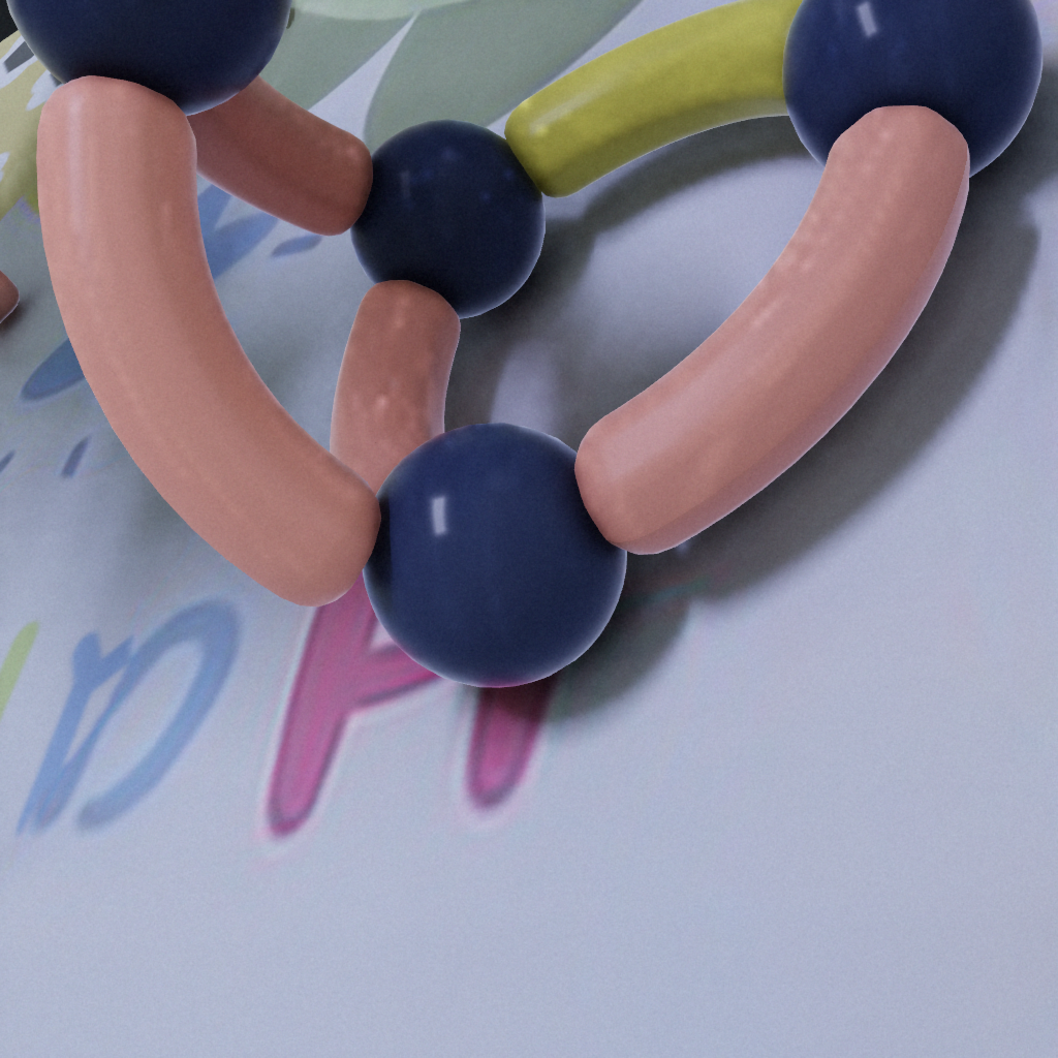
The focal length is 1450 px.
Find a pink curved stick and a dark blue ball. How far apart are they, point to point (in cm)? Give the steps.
Pink curved stick: at (873, 235), depth ≈ 17.7 cm
Dark blue ball: at (468, 210), depth ≈ 24.7 cm
Difference in the image plane ≈ 5.5 cm
Depth difference = 24.7 − 17.7 = 7.0 cm
Straight-line distance = √(difference in the image plane² + depth difference²) = √(5.5² + 7.0²) = 8.9 cm
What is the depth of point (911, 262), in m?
0.178
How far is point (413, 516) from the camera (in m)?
0.182
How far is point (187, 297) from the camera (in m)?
0.173
